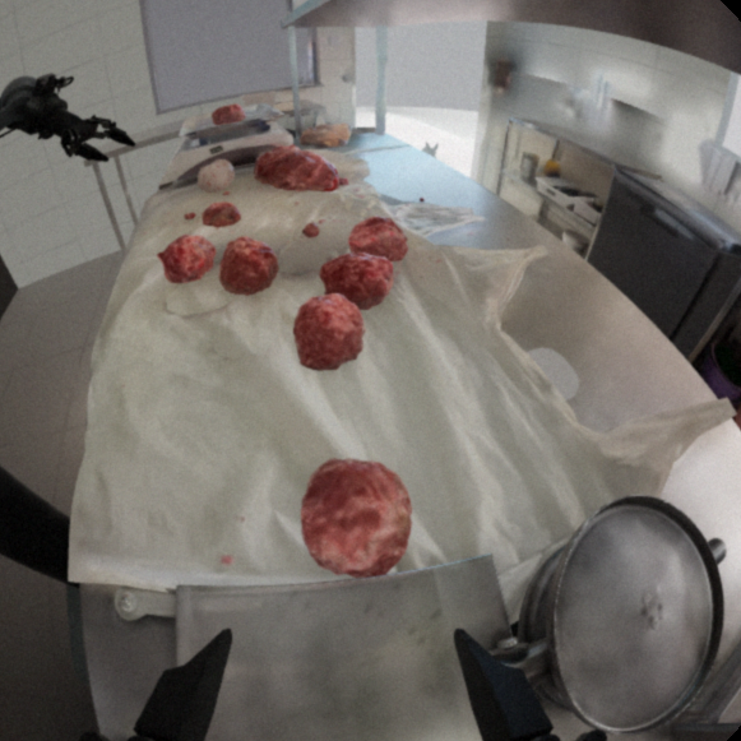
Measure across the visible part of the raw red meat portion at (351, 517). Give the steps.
Real size ≈ 6.8 cm
Opposite edges: (300, 517), (410, 517)
Size in pixels = 410 - 300 = 110 px
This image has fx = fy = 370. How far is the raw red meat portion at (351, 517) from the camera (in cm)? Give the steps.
Distance from the camera = focal length · real size / size in pixels = 370 · 6.8 / 110 = 22.9 cm
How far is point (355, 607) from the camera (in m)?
0.18
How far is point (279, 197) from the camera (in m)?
0.64
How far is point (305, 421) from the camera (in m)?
0.30
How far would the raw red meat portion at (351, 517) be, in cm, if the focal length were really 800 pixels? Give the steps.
Distance from the camera = focal length · real size / size in pixels = 800 · 6.8 / 110 = 49.5 cm
